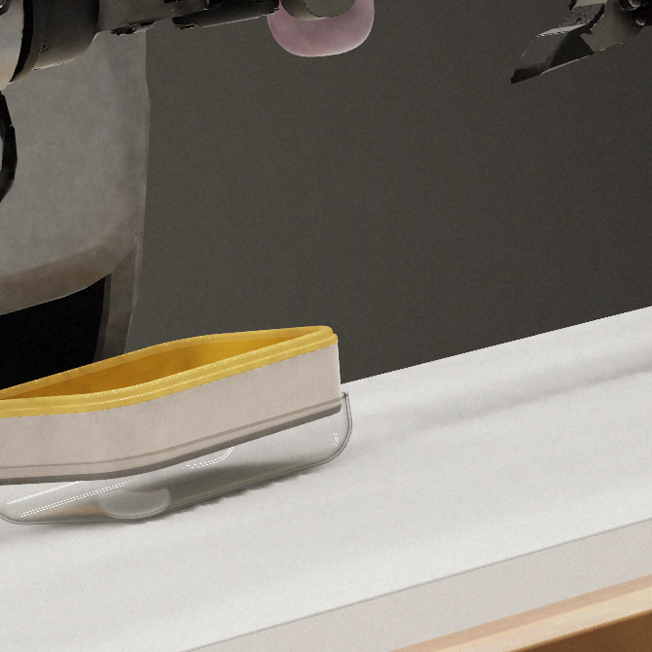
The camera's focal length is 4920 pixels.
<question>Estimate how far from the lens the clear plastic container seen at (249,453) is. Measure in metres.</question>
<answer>Roughly 1.82 m.</answer>
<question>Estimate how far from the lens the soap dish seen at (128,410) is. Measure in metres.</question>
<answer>Roughly 1.78 m.</answer>
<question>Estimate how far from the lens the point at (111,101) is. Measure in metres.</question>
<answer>Roughly 2.18 m.</answer>
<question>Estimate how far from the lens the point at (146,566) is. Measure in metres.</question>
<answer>Roughly 1.68 m.</answer>
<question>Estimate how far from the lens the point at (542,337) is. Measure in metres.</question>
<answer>Roughly 2.19 m.</answer>
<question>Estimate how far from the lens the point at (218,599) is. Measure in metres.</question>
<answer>Roughly 1.57 m.</answer>
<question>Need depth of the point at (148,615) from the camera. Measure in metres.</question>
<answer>Depth: 1.57 m.</answer>
